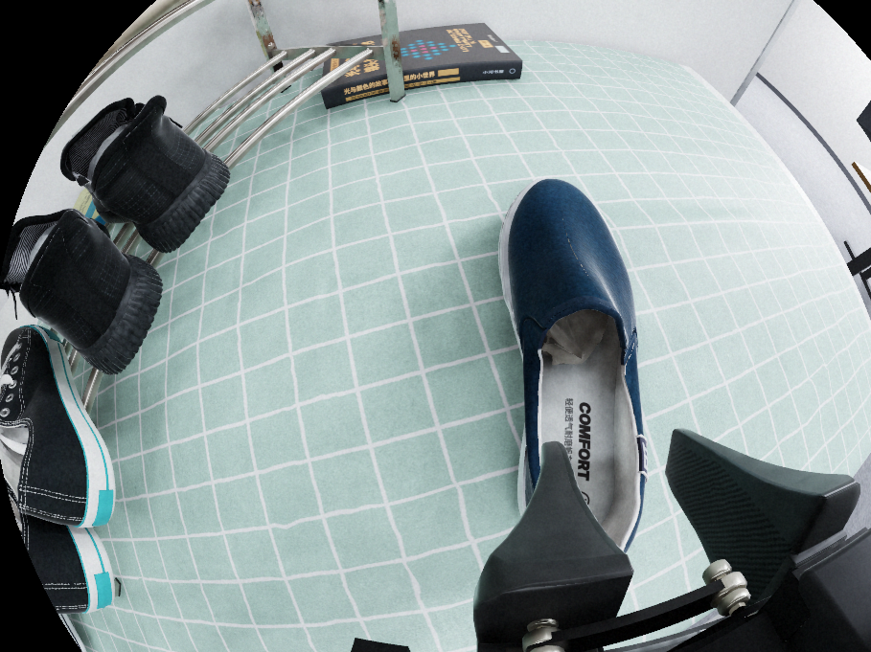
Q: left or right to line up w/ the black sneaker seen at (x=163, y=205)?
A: left
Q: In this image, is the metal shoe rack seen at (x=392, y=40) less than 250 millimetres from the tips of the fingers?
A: nope
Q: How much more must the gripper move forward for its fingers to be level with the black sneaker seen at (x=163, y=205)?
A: 5.4 centimetres
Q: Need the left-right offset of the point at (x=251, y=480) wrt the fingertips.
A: left: 21.9 centimetres
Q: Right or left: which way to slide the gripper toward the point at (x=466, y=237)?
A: left
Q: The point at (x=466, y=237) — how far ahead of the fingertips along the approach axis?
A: 17.5 centimetres
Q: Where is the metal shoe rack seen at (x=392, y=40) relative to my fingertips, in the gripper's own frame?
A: left: 14.8 centimetres, up: 31.9 centimetres and forward: 21.9 centimetres
